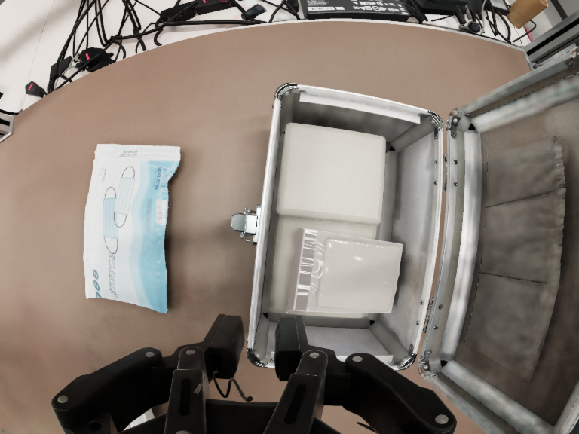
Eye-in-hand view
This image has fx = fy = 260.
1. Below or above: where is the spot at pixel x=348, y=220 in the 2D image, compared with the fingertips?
above
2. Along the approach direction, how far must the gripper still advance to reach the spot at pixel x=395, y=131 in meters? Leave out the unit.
0.112
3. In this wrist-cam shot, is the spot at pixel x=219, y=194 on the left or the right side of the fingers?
left
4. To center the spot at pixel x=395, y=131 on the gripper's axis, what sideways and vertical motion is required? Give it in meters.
right by 0.144; up by 0.171
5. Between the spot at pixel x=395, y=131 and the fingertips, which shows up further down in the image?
the fingertips
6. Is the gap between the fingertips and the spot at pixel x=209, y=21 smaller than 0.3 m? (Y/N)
N
